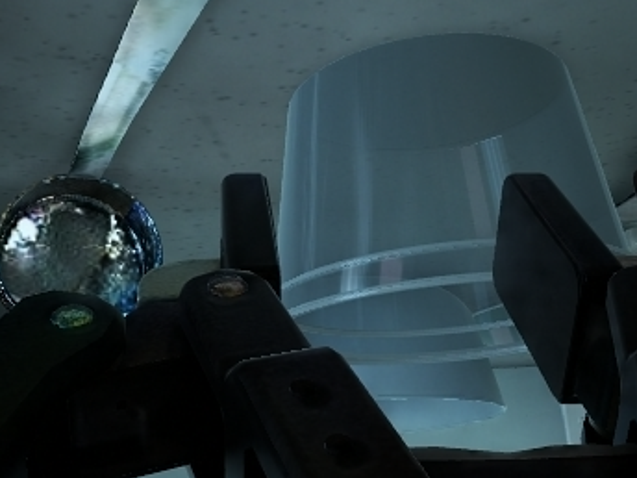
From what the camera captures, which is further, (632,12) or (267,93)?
(267,93)

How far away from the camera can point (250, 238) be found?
0.457 feet

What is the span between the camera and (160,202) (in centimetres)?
38.7

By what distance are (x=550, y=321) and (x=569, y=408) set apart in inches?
28.04

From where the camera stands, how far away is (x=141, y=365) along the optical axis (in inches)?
4.52

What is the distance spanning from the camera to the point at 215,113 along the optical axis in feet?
1.024

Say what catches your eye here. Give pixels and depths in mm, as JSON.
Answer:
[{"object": "steel ladle", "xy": [37, 256], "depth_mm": 350}]

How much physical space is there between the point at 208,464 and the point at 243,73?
0.177m

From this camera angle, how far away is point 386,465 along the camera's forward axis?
8.7cm

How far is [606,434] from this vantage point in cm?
13.5

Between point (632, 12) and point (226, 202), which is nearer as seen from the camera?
point (226, 202)

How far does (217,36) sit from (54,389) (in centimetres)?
17.5

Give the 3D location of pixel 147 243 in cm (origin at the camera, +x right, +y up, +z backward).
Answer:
(-6.2, -0.2, -35.8)

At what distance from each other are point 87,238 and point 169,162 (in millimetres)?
42

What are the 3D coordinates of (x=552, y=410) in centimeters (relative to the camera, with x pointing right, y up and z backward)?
(19.1, -14.0, -83.0)

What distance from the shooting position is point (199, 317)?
0.116 metres

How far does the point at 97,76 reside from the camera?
0.924 feet

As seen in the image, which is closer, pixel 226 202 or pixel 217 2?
pixel 226 202
